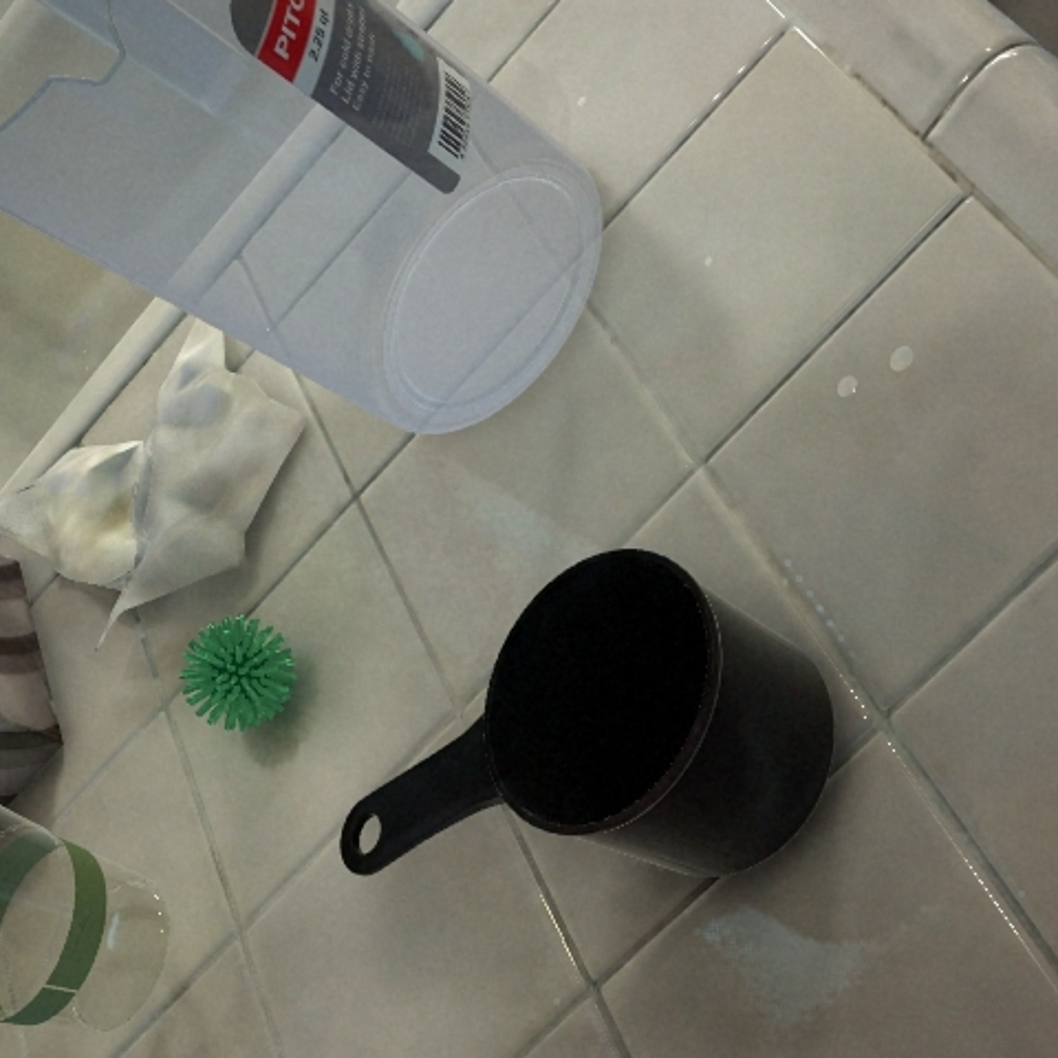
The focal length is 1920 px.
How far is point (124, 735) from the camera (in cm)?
73.1
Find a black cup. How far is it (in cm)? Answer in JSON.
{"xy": [682, 735], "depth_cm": 54.5}
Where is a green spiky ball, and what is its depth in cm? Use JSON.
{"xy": [252, 691], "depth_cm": 65.4}
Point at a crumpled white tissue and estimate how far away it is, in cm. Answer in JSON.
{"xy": [221, 479], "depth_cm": 73.3}
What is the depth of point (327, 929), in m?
0.615
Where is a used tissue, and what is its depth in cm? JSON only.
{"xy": [73, 516], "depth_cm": 76.4}
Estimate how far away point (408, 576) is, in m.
0.654
